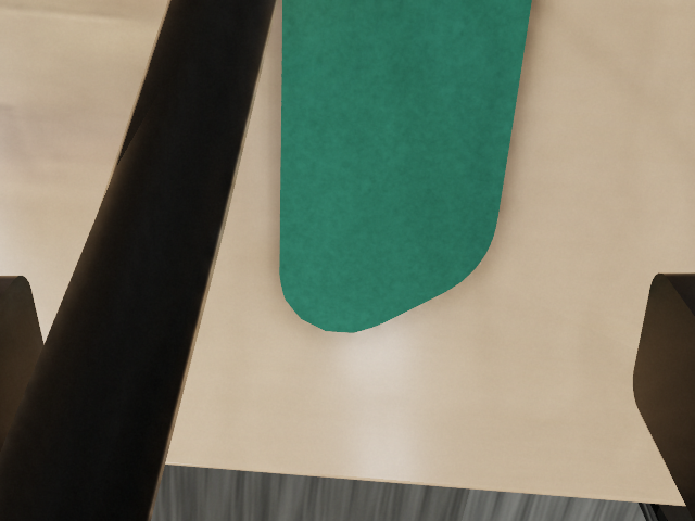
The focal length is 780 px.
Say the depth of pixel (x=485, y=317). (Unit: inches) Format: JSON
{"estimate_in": 10.1}
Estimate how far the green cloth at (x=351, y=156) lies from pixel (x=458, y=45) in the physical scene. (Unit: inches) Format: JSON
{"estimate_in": 1.7}
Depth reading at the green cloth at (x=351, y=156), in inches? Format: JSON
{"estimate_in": 8.7}
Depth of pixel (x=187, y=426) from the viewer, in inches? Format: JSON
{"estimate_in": 11.0}
